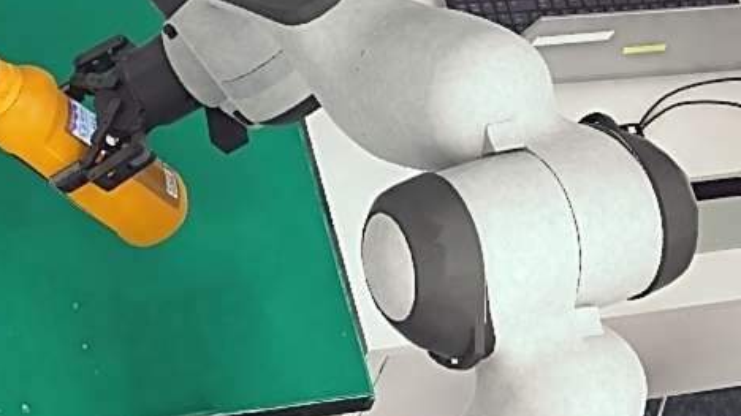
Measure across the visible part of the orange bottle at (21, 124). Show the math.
Real span ≈ 7.7 cm
Opposite edges: (3, 150), (55, 80)
Span in the image = √((55 - 3)² + (150 - 80)²) = 87 px
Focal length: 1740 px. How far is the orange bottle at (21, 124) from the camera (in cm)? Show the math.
Distance = focal length · real span / span in the image = 1740 · 7.7 / 87 = 154.0 cm
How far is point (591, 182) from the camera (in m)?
1.05
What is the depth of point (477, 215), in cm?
102.8
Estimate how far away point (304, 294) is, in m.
1.81
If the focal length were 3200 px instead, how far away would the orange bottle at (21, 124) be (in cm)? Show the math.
Distance = focal length · real span / span in the image = 3200 · 7.7 / 87 = 283.2 cm
